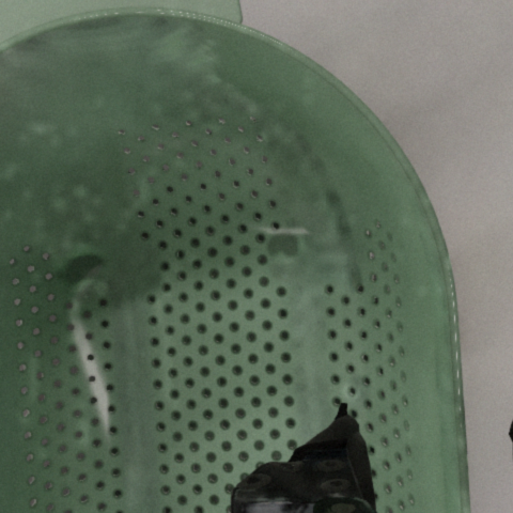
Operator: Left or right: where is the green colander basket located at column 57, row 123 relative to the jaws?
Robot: Left.
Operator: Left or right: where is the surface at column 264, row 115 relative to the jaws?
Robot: Left.
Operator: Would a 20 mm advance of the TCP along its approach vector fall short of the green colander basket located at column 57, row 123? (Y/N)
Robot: Y.
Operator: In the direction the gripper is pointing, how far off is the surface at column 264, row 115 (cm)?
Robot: 4.4 cm.
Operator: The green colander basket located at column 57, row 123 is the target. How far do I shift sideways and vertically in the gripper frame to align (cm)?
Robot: 12.8 cm to the left; 9.9 cm up.
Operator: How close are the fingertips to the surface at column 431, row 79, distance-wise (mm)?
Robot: 141 mm.
